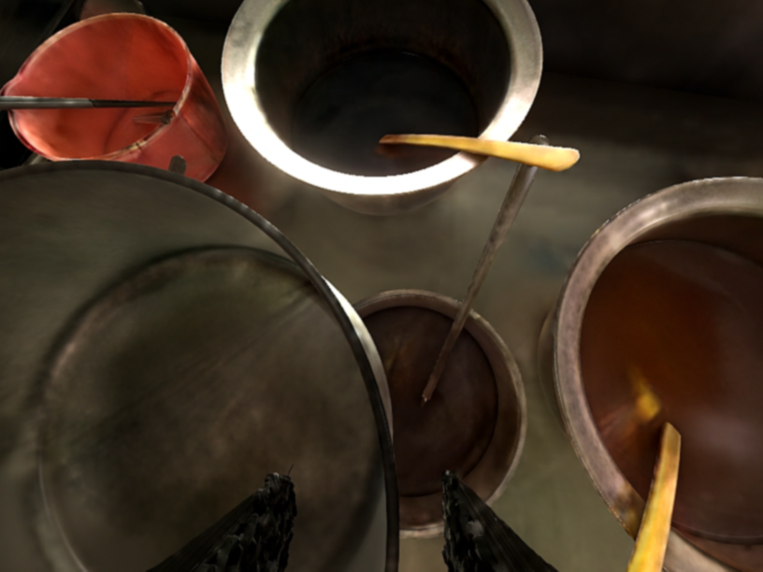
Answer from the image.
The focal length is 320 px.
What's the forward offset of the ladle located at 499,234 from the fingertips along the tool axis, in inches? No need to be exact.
7 inches forward.
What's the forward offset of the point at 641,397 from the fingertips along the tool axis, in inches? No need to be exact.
6 inches forward.
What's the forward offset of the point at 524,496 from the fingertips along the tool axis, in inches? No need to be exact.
8 inches forward.
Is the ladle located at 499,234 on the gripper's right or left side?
I'm going with right.
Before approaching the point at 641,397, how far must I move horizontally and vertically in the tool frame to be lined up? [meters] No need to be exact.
Move 0.20 meters right and 0.06 meters down.
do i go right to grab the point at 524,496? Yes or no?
yes
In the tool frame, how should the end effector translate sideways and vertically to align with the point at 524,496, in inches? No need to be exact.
You'd move 5 inches right and 7 inches down.
